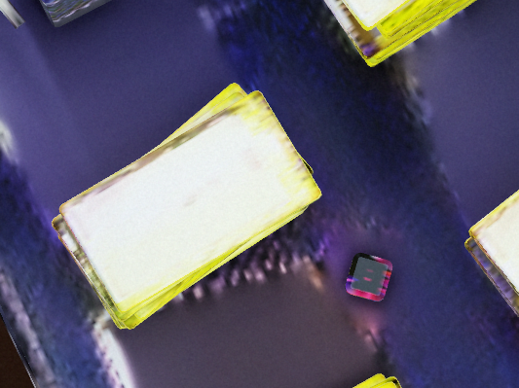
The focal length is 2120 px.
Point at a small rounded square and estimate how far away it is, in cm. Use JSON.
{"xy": [362, 284], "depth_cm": 106.3}
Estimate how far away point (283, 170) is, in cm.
100.5
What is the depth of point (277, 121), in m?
1.01
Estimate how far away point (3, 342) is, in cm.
183.0
